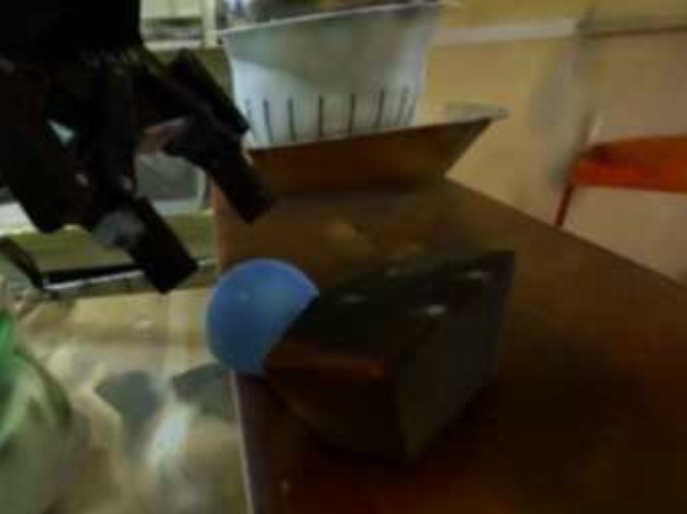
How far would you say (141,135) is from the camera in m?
0.180

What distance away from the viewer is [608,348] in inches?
9.84

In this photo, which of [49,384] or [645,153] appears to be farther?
[645,153]

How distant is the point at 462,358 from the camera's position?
7.16 inches

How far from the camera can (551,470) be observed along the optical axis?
0.571 feet

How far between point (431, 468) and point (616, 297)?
0.184 meters

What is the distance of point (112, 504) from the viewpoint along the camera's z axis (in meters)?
0.279

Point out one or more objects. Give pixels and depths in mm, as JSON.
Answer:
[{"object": "dark angular block", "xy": [448, 307], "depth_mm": 160}, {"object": "tray", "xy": [395, 149], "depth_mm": 477}]

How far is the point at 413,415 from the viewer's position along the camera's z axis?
0.157 metres

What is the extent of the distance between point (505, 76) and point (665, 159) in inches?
21.51

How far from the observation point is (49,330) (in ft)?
1.540

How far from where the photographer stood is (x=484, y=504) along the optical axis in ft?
0.512

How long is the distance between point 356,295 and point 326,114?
11.83 inches

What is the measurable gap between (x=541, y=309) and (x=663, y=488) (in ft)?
0.383

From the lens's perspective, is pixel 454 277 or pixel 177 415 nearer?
pixel 454 277

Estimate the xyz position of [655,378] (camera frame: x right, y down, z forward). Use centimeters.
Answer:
(12.6, 5.5, 23.0)

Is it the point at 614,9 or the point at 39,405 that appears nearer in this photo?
the point at 39,405

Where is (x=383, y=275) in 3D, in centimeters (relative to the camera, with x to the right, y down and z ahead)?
(1.3, 0.9, 20.3)
